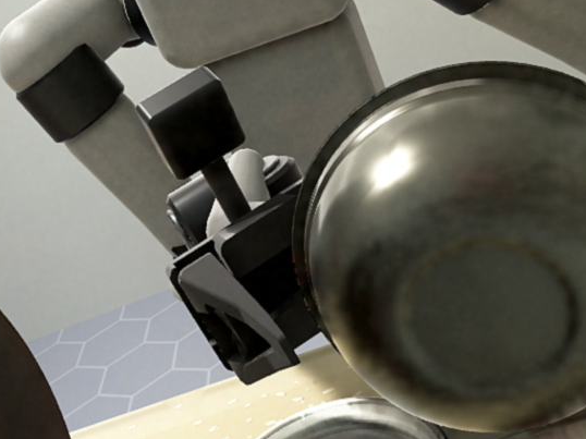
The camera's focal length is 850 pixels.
what depth is point (409,407) at
Answer: around 32.0 centimeters
What distance is there between the metal bowl at (475,285) and point (541,369)?
Answer: around 3.9 centimeters
How do point (264,325) and point (431,312) compare, which is closer to the camera?
Answer: point (431,312)
Distance of point (409,407) relative to point (456,400)?
Answer: around 2.0 centimeters
Is the metal bowl at (475,285) less than 70 centimeters from the camera? Write 1 for yes and 0 for no.
Answer: 1
is point (21,59) closer than 30 centimeters to the camera
Write 1 for yes and 0 for no.
Answer: 0
Find the distance between point (456,400) and the camera.
Answer: around 30.8 centimeters
Relative to the camera, is point (569,36) nearer than point (541,369)? Write 1 for yes and 0 for no.
Answer: 0
